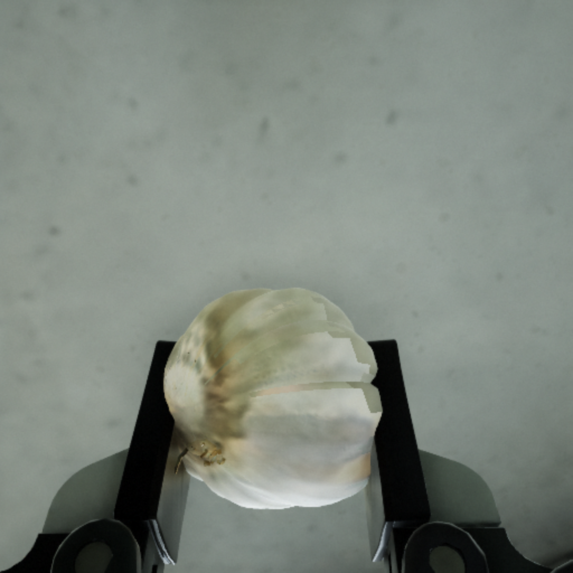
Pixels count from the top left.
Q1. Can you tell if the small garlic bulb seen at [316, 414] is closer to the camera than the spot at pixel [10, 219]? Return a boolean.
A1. True

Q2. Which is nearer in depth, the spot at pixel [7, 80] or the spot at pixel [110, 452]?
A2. That's the spot at pixel [7, 80].

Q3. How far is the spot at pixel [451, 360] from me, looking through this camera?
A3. The spot at pixel [451, 360] sits about 0.159 m away.

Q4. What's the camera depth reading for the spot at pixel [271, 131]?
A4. That's 0.131 m.

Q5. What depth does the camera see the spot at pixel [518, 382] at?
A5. 0.165 m, roughly.

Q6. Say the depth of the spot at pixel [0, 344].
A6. 0.140 m or so.

